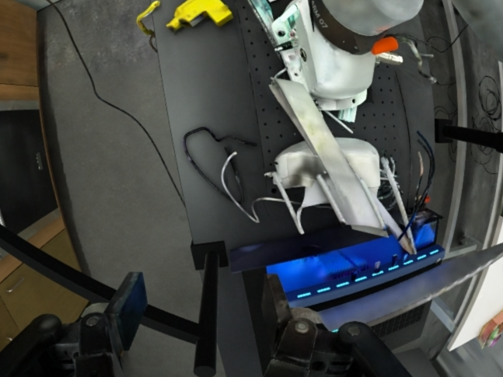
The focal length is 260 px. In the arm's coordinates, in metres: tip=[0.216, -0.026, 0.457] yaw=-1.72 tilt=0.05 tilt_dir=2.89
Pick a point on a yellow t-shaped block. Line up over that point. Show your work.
Yellow t-shaped block: pixel (197, 11)
Where the gripper would land: (216, 165)
Offset right in the image ≈ -0.033 m
Offset up in the image ≈ 0.286 m
Image right, in the arm's axes = (cos(yaw), sin(yaw)) = (cos(-1.72), sin(-1.72)) = (-0.149, -0.989)
Image up, in the arm's axes = (-sin(yaw), cos(yaw)) = (0.989, -0.149)
Move = offset right × image right + offset up × image up = -0.033 × (-0.149, -0.989) + 0.286 × (0.989, -0.149) = (0.288, -0.010) m
Target = tip + move = (0.216, -0.026) + (0.288, -0.010) = (0.504, -0.036) m
Distance to move = √(0.288² + (-0.010)²) = 0.288 m
Lined up to begin with (within 0.02 m)? 0.288 ≥ 0.02, so no
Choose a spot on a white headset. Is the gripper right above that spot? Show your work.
White headset: pixel (351, 166)
Where the gripper would land: (216, 165)
Offset right in the image ≈ 0.207 m
Offset up in the image ≈ 0.024 m
Image right, in the arm's axes = (cos(yaw), sin(yaw)) = (cos(-1.72), sin(-1.72)) = (-0.149, -0.989)
Image up, in the arm's axes = (-sin(yaw), cos(yaw)) = (0.989, -0.149)
Move = offset right × image right + offset up × image up = 0.207 × (-0.149, -0.989) + 0.024 × (0.989, -0.149) = (-0.007, -0.208) m
Target = tip + move = (0.216, -0.026) + (-0.007, -0.208) = (0.209, -0.234) m
Distance to move = √((-0.007)² + (-0.208)²) = 0.208 m
Lined up (within 0.02 m)? 0.208 ≥ 0.02, so no
